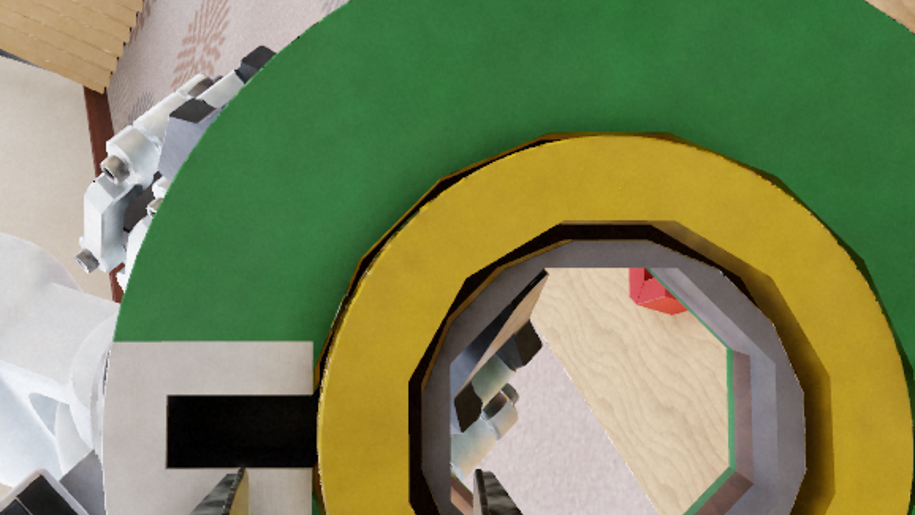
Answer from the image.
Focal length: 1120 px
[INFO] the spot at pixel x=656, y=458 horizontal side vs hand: Right.
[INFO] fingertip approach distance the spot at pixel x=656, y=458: 36.2 cm.
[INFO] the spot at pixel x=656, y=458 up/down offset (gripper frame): Down 22.9 cm.
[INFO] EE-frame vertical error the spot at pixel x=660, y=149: Up 3.1 cm.
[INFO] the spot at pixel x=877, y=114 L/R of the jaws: Right.
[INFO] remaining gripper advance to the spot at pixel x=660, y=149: 2.5 cm.
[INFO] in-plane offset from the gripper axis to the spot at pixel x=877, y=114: Right 6.4 cm / up 3.5 cm.
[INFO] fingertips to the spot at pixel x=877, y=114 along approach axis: 2.9 cm.
